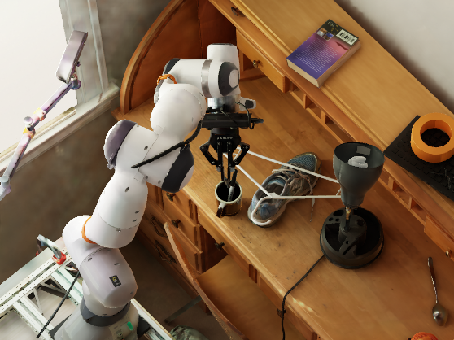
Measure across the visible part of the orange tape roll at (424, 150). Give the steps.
True size ≈ 12.5 cm
Edges: (431, 162), (438, 113)
Apparent size = √((438 − 431)² + (162 − 113)²) = 49 px
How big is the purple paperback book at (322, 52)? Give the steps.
True size ≈ 17.2 cm
Edges: (300, 75), (345, 30)
Apparent size = √((345 − 300)² + (75 − 30)²) = 64 px
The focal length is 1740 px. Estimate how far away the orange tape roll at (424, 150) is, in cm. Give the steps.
Depth = focal length × true size ÷ apparent size = 1740 × 12.5 ÷ 49 = 443.9 cm
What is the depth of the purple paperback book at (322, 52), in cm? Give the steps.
Depth = focal length × true size ÷ apparent size = 1740 × 17.2 ÷ 64 = 467.6 cm
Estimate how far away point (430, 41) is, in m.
4.339
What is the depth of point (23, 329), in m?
4.532
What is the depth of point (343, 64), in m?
4.460
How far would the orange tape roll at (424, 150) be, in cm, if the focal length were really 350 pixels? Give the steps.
Depth = focal length × true size ÷ apparent size = 350 × 12.5 ÷ 49 = 89.3 cm
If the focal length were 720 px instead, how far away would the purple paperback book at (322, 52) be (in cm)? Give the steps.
Depth = focal length × true size ÷ apparent size = 720 × 17.2 ÷ 64 = 193.5 cm
